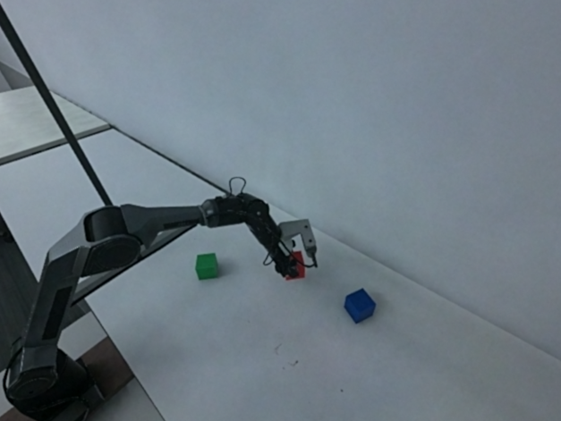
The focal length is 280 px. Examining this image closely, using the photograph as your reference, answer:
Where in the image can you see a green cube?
(209, 265)

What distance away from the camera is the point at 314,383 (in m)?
0.575

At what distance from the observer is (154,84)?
1.146 meters

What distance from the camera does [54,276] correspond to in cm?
41.3

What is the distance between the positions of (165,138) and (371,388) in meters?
1.294

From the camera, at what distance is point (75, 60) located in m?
1.632

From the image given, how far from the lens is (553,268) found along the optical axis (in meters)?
0.507

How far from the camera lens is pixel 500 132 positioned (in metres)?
0.453

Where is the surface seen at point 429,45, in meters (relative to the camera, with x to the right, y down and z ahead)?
(0.250, -0.278, 0.454)

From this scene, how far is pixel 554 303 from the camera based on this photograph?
53.8 cm

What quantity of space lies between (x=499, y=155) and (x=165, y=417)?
2.533 feet

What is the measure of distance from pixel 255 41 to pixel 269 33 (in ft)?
0.181

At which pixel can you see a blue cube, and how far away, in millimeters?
(357,307), 644 millimeters

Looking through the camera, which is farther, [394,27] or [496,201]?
[496,201]

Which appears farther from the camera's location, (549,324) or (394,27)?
(549,324)

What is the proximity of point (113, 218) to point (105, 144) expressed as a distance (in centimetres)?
124.2

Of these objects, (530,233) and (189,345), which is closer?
(530,233)

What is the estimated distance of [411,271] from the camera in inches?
29.00

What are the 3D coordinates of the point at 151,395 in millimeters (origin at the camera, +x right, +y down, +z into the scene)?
(-258, 369, 569)
